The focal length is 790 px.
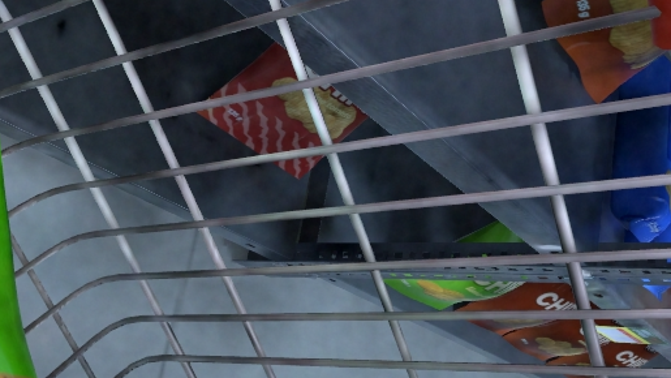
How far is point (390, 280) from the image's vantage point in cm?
125.4

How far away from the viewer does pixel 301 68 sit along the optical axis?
0.241 metres

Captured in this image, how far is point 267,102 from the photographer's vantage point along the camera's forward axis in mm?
950

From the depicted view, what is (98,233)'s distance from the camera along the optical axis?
313 millimetres

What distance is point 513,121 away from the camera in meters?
0.223

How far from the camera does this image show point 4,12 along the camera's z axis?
0.898ft

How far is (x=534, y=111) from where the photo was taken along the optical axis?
0.731 ft

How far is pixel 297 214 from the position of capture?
268mm

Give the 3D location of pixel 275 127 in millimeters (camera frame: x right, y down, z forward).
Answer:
(-76, -77, 990)

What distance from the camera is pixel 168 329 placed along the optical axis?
0.335 metres
